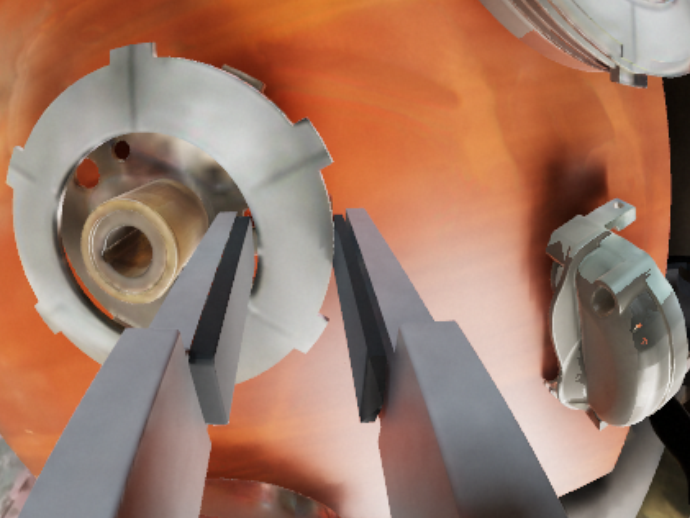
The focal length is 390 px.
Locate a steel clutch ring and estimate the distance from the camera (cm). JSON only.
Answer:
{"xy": [277, 209], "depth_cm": 7.8}

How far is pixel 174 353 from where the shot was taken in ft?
0.115

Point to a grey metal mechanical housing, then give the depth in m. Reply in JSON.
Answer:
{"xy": [613, 359], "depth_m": 0.092}

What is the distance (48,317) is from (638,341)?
0.539 ft

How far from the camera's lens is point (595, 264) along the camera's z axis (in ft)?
0.322

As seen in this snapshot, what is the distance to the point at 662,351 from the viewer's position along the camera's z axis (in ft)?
0.267

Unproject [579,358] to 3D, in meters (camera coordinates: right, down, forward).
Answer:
(0.085, 0.034, 0.118)

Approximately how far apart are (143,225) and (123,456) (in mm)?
65

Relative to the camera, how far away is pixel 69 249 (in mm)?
103

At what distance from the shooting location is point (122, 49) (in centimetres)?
6.2

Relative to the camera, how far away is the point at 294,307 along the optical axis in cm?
8.6

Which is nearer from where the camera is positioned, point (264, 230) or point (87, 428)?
point (87, 428)

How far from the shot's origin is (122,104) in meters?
0.067

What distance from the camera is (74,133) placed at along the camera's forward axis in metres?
0.068

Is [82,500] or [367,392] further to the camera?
[367,392]

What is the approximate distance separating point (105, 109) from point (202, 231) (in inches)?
1.67

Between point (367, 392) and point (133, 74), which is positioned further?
point (133, 74)

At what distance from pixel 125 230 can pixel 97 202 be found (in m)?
0.025

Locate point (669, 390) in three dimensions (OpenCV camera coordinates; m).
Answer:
(0.103, 0.039, 0.086)
